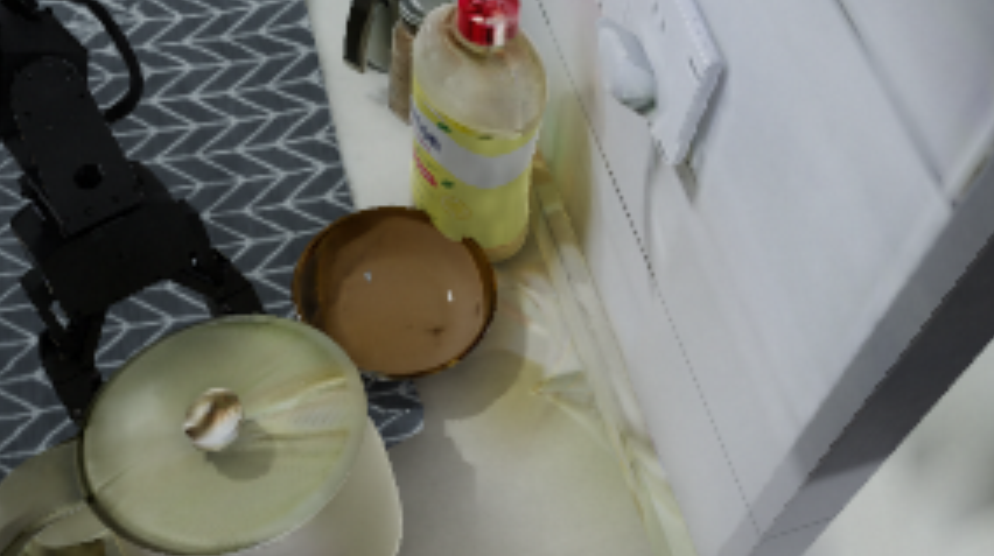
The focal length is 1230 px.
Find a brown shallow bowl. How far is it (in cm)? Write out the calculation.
Position in the image: (414, 267)
Opposite edges: (327, 227), (469, 353)
Size in the image = √((469 - 327)² + (353 - 227)²) = 190 px
Real size ≈ 13.8 cm
Distance from the camera = focal length · real size / size in the image = 1230 · 13.8 / 190 = 89.3 cm
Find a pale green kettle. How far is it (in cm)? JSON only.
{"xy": [204, 494], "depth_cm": 59.3}
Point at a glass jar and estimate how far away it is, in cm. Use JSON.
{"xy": [376, 5], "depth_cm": 91.4}
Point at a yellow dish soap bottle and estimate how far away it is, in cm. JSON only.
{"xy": [502, 99], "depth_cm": 76.8}
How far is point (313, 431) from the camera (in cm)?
61.2
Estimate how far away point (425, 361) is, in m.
0.862
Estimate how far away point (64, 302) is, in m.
0.659
